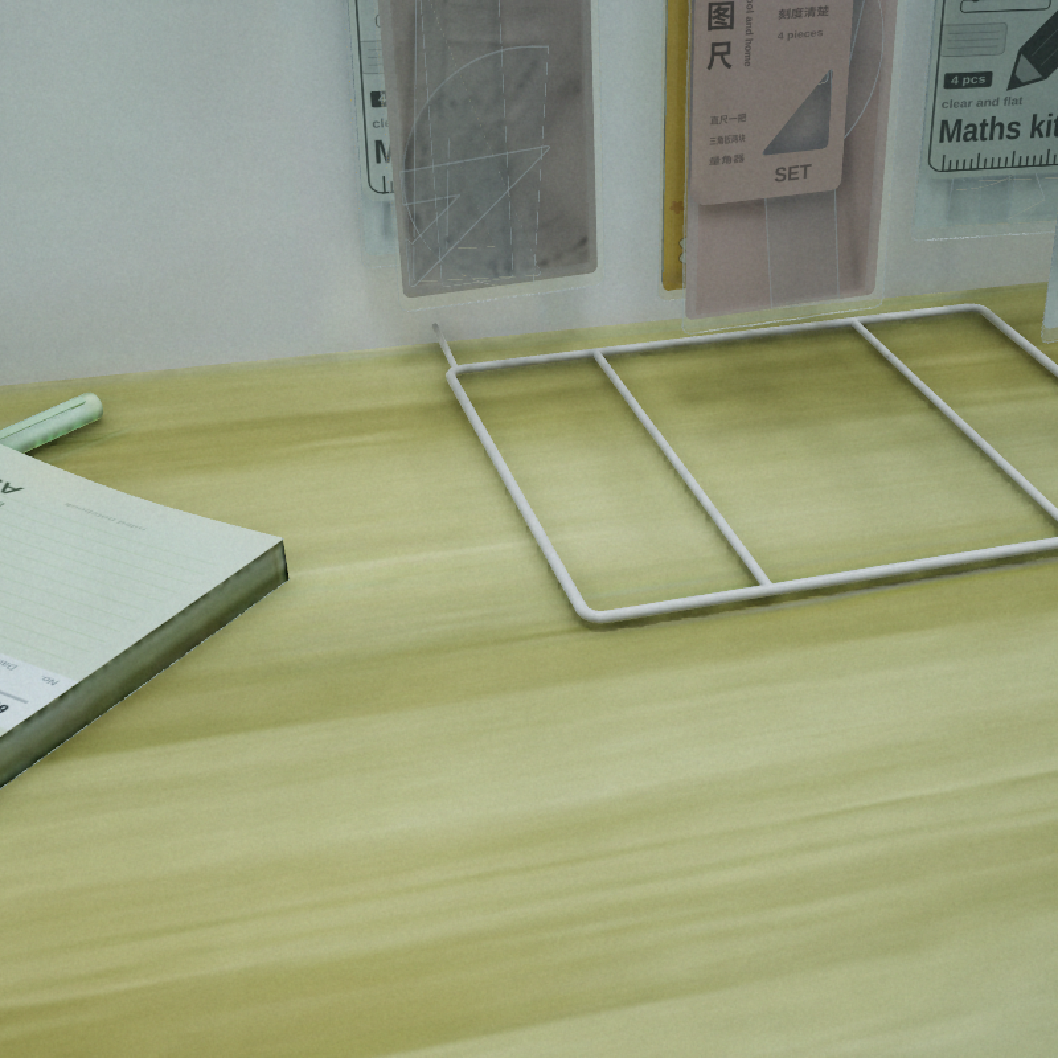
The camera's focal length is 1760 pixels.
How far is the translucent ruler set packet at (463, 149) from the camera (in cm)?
68.1
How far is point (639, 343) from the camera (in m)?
0.795
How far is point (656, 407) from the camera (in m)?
0.738
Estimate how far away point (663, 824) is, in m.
0.505
